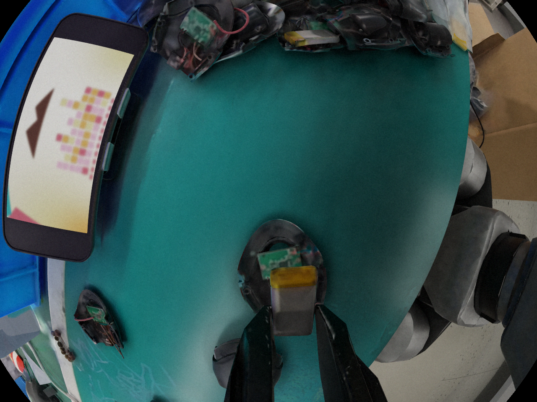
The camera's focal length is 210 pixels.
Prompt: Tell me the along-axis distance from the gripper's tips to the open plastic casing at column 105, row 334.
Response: 1.8 centimeters

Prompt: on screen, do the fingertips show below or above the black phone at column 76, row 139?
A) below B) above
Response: A

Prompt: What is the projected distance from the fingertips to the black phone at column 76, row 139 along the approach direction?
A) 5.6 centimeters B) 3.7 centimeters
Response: B

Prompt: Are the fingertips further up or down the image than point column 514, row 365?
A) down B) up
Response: B

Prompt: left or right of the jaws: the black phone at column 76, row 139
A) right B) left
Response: B

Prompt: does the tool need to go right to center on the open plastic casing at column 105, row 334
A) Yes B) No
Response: B

